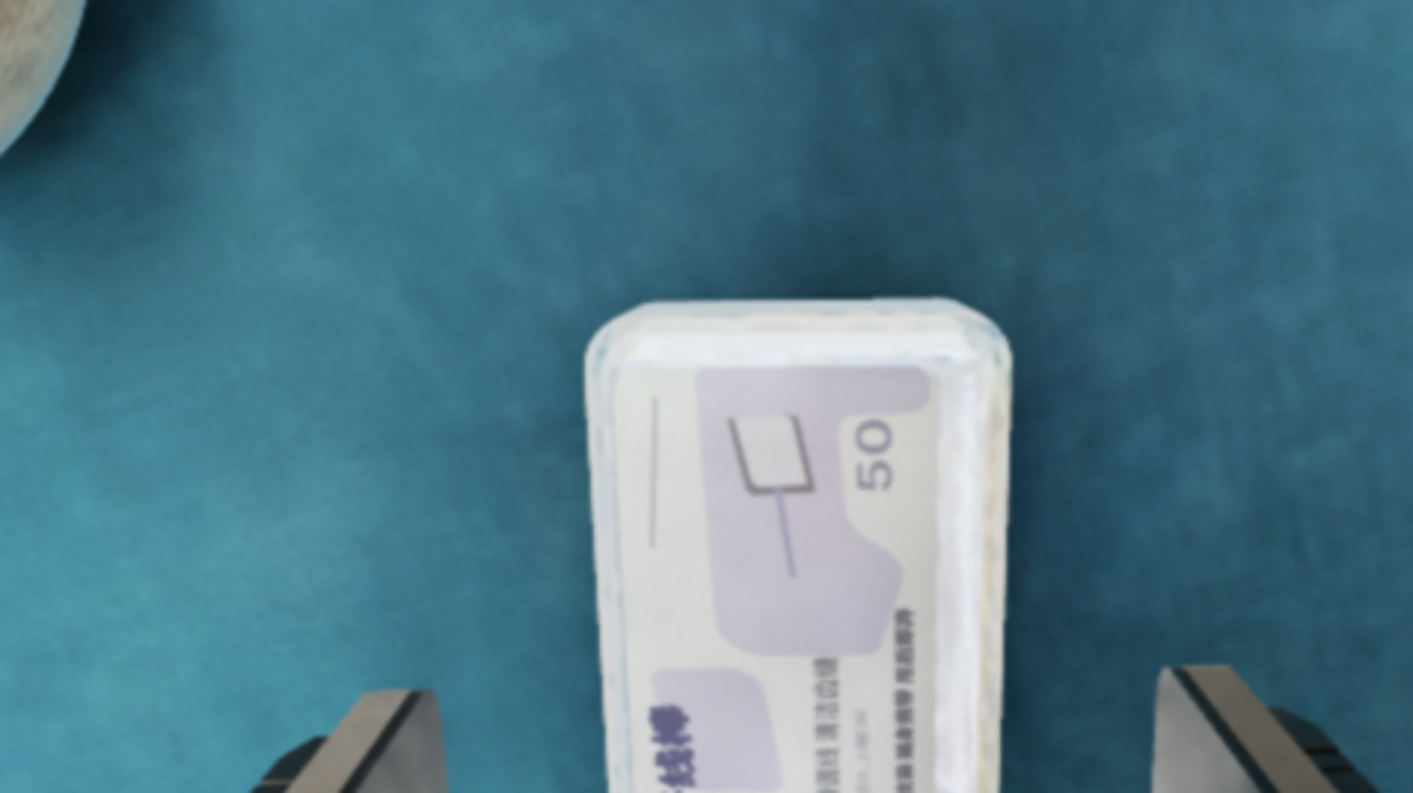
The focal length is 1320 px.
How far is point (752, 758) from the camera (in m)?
0.196
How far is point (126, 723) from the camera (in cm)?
22.8
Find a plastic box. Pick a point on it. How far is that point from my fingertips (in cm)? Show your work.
Where the fingertips would meet: at (800, 742), depth ~ 15.3 cm
Plastic box: at (779, 565), depth ~ 18.7 cm
Forward = object depth - fingertip depth = 18.7 - 15.3 = 3.4 cm
Right of the fingertips ~ -0.3 cm
Down from the fingertips ~ -1.9 cm
Total distance = sqrt(forward**2 + right**2 + down**2) = sqrt(3.4**2 + (-0.3)**2 + (-1.9)**2) = 3.9 cm
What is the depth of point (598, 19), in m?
0.197
